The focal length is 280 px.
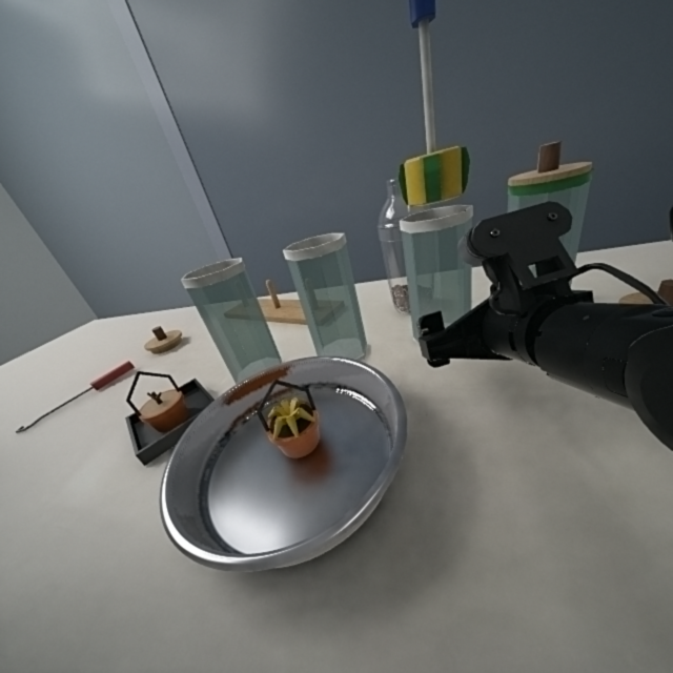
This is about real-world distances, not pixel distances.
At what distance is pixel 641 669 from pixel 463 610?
3.17 inches

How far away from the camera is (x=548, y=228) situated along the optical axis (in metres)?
0.20

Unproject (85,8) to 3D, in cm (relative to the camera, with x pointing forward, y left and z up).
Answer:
(99.1, 90.1, 117.7)

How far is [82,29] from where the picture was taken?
1034 millimetres

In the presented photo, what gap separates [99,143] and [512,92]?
5.484 ft

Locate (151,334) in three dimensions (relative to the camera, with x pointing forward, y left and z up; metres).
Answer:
(0.760, 0.508, 0.004)

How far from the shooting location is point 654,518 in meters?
0.18

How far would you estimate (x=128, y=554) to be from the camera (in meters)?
0.25

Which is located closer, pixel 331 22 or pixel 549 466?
pixel 549 466

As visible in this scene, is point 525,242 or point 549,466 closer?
point 525,242

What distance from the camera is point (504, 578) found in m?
0.18

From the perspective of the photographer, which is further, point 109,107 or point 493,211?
point 109,107

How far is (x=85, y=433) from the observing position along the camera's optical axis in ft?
1.39

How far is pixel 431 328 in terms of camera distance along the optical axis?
27.1cm

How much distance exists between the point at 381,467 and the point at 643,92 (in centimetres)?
105.0

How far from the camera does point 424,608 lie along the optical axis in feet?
0.57

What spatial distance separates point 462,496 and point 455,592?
6.4cm

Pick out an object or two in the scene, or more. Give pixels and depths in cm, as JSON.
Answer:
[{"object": "yellow plant", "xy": [300, 425], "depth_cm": 28.2}, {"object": "metal dish", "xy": [211, 514], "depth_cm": 26.0}, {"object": "translucent teal container", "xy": [253, 341], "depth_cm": 38.7}, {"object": "wooden lid", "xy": [547, 158], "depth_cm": 32.8}, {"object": "plant pot", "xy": [159, 406], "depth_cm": 36.9}]
